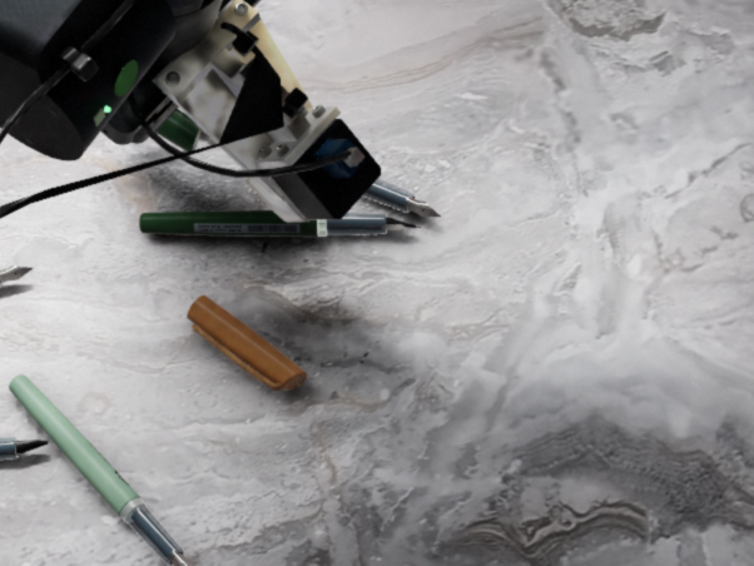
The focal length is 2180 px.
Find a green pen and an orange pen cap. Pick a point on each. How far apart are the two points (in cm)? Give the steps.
Green pen: pixel (118, 497), depth ≈ 89.8 cm
Orange pen cap: pixel (233, 343), depth ≈ 92.9 cm
Difference in the image plane ≈ 7.7 cm
Depth difference = 92.9 - 89.8 = 3.1 cm
Straight-line distance = √(difference in the image plane² + depth difference²) = √(7.7² + 3.1²) = 8.3 cm
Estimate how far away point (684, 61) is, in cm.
99.7
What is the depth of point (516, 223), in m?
0.961
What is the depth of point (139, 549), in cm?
89.7
